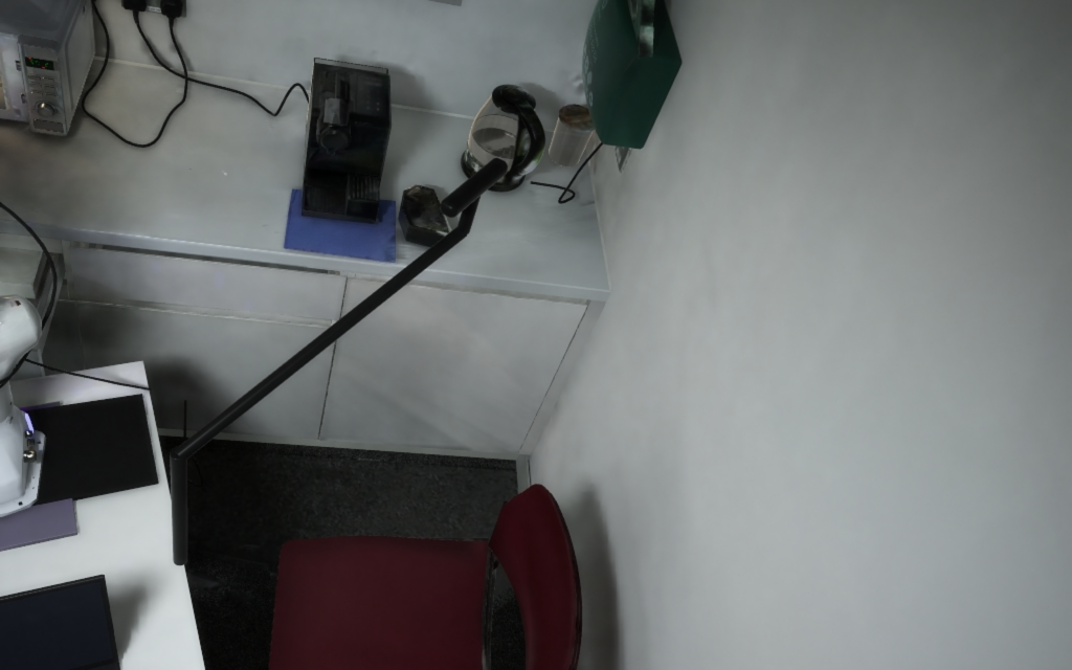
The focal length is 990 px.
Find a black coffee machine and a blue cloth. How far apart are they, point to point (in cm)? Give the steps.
Black coffee machine: pixel (335, 127), depth ≈ 212.4 cm
Blue cloth: pixel (300, 226), depth ≈ 225.5 cm
Difference in the image plane ≈ 22.6 cm
Depth difference = 225.5 − 212.4 = 13.1 cm
Distance = √(difference in the image plane² + depth difference²) = √(22.6² + 13.1²) = 26.1 cm
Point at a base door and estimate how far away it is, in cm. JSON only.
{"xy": [450, 355], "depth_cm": 254.7}
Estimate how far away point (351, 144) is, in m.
2.234
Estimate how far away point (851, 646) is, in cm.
130.9
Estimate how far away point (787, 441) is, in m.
1.521
